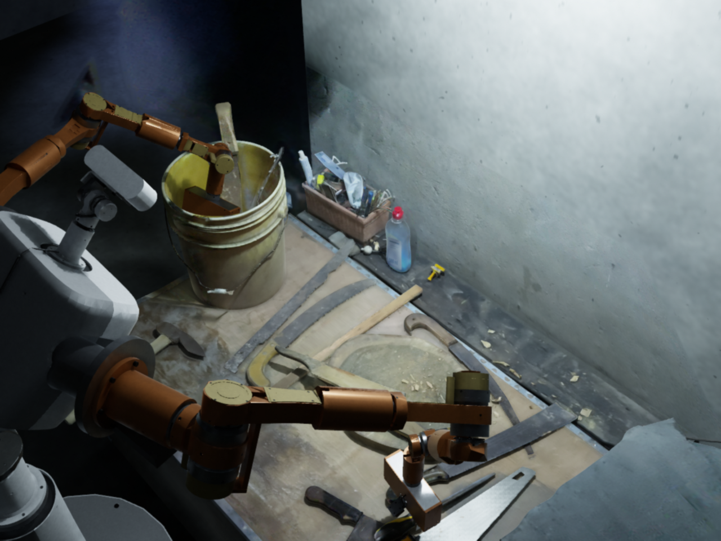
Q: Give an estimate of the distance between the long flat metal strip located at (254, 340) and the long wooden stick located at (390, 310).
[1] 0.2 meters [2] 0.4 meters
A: [2] 0.4 meters
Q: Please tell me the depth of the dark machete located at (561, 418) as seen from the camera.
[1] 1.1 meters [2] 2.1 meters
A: [2] 2.1 meters
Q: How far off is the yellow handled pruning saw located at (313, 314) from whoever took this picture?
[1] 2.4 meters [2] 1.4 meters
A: [1] 2.4 meters
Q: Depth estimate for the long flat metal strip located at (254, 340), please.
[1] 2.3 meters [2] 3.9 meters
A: [1] 2.3 meters
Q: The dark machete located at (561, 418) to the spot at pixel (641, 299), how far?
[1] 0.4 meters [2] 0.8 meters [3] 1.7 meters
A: [1] 0.4 meters
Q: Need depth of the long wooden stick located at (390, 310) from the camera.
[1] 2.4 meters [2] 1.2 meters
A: [1] 2.4 meters
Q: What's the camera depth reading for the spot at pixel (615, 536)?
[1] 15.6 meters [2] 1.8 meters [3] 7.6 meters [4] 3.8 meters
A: [2] 1.8 meters
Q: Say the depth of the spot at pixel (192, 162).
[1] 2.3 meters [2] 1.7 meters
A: [1] 2.3 meters
